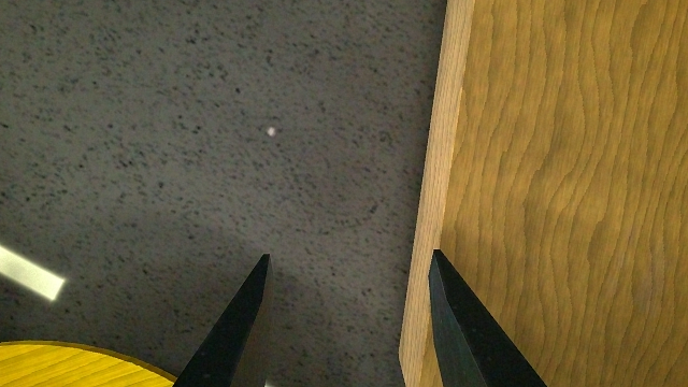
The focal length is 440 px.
So is the point at (608, 237) left of the fingers, or right of them?
right
How much do the fingers need to go left or right to get in line with the point at (477, 206)? Use cm. No need to be exact. Leave out the unit. Use signs: + is right.
4
how far r the fingers from the point at (232, 284)
Use cm. No need to be exact. Leave out the unit.
9
Robot self-check: advance 6 cm in gripper direction; still short of the point at (477, 206)? (Y/N)
N
